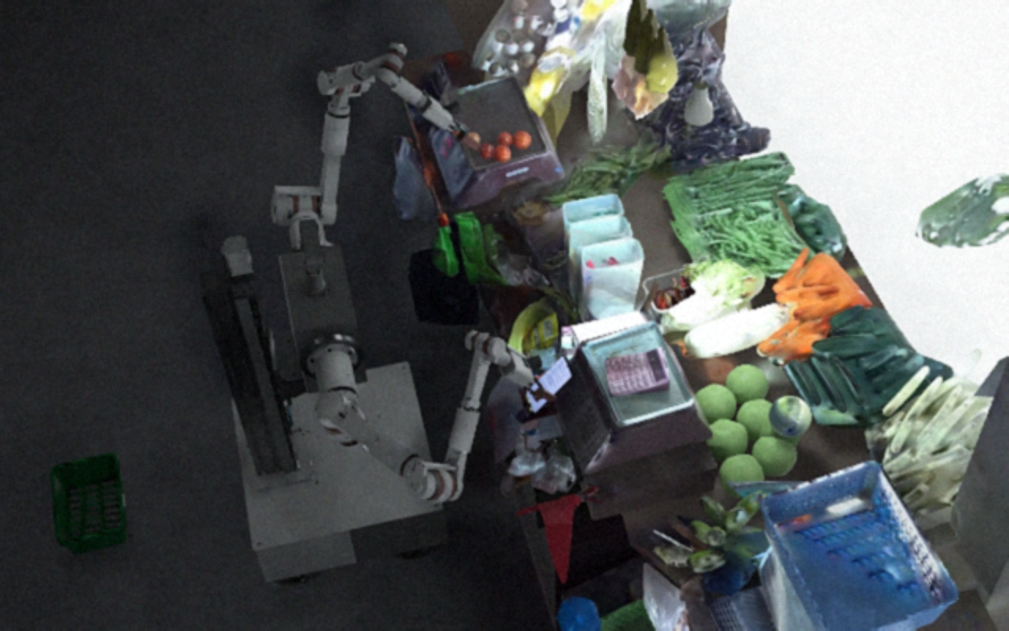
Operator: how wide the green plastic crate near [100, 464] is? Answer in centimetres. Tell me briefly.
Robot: Approximately 23 cm.
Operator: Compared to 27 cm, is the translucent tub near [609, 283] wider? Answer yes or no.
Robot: No
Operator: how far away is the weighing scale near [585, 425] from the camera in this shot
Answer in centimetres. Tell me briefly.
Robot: Roughly 365 cm from the viewpoint.
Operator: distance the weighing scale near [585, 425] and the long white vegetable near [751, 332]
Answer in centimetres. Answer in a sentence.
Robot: I'd say 55 cm.
